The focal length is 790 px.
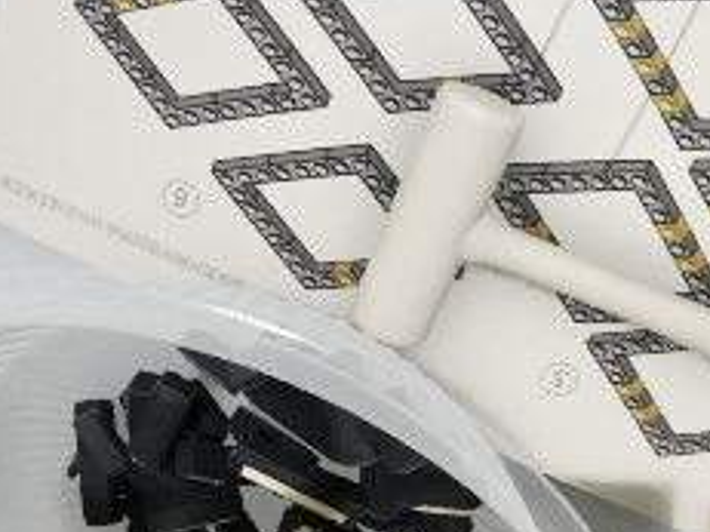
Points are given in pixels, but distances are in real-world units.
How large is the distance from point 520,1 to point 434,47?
0.017 meters

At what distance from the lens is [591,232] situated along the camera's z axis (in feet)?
0.466

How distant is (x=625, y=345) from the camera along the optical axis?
15.0cm

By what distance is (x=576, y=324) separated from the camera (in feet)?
0.493

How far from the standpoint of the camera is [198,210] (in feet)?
0.505

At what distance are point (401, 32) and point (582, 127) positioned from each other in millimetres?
36

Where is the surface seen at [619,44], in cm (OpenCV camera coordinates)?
(4.5, -3.9, 12.7)

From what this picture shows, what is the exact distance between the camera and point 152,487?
16.7 centimetres

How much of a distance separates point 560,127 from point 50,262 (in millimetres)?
112

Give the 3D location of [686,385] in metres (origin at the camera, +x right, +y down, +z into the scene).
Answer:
(0.069, 0.024, 0.152)

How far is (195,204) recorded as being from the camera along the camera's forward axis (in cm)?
15.3

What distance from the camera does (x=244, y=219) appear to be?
0.502 ft

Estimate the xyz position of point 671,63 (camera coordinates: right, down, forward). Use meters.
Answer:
(0.055, -0.036, 0.127)

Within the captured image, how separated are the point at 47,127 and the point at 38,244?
0.029 meters

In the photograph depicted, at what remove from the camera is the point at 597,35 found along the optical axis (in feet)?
0.417

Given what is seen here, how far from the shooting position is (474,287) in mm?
151
